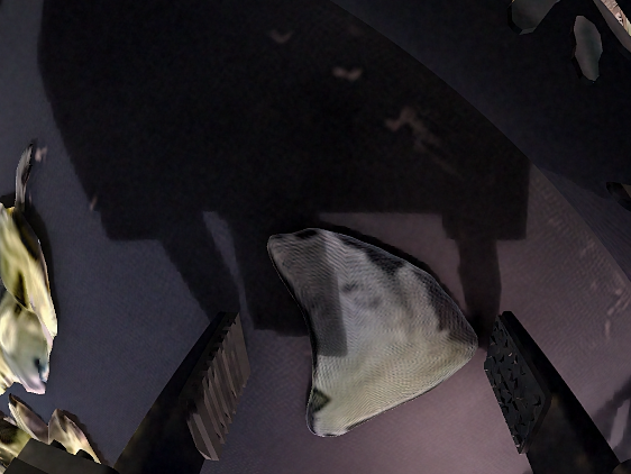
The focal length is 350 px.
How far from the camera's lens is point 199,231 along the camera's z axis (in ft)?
0.362

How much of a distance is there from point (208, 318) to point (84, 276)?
57 mm

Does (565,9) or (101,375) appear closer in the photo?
(565,9)

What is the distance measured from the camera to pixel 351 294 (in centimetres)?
10.3

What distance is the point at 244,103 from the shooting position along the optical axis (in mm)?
99

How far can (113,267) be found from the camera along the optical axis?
118mm

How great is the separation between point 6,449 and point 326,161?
290 millimetres

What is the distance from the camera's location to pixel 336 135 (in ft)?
0.322

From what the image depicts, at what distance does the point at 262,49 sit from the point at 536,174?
90 mm

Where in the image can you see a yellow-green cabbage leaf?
(2, 333)

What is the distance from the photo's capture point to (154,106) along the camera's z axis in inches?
4.02

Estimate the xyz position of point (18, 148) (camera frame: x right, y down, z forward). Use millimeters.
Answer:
(-128, -40, 112)

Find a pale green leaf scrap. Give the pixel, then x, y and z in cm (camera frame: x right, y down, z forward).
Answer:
(392, 324), at (2.3, 2.6, 10.4)

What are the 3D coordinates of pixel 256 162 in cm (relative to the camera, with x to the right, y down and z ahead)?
(-1.8, -2.2, 10.3)

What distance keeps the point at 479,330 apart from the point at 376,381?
3.9 cm

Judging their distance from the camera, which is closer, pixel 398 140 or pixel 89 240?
pixel 398 140

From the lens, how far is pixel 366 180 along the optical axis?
10.0 cm

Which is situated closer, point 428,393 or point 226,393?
point 226,393

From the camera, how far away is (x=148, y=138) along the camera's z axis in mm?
105
